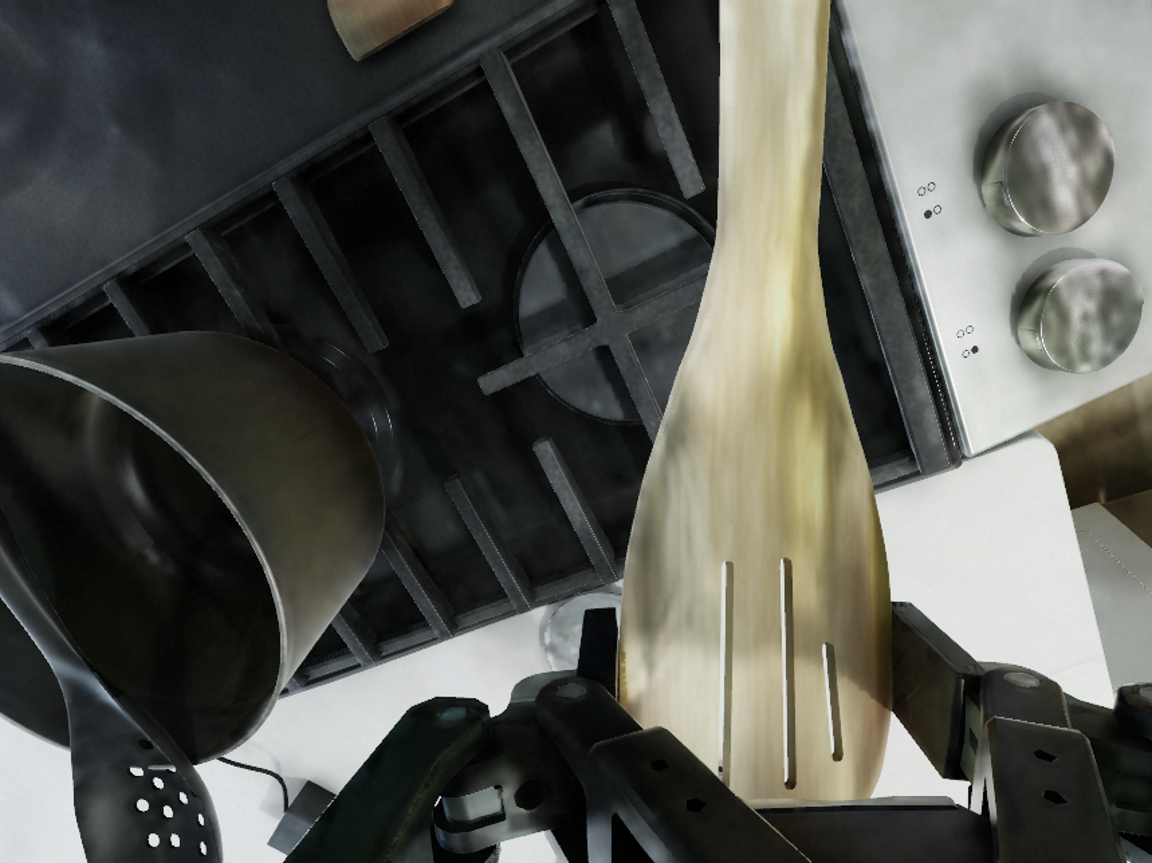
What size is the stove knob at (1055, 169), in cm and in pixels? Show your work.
Real size ≈ 5.7 cm
Opposite edges: (981, 169), (1114, 169)
Size in pixels = 1114 − 981 = 133 px
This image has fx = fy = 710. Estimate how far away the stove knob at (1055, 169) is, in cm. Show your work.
Depth = focal length × real size ÷ size in pixels = 710 × 5.7 ÷ 133 = 30.4 cm
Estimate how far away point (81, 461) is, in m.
0.39
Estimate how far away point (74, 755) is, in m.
0.31
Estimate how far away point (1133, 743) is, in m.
0.11
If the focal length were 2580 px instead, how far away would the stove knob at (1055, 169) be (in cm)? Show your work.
Depth = focal length × real size ÷ size in pixels = 2580 × 5.7 ÷ 133 = 110.6 cm
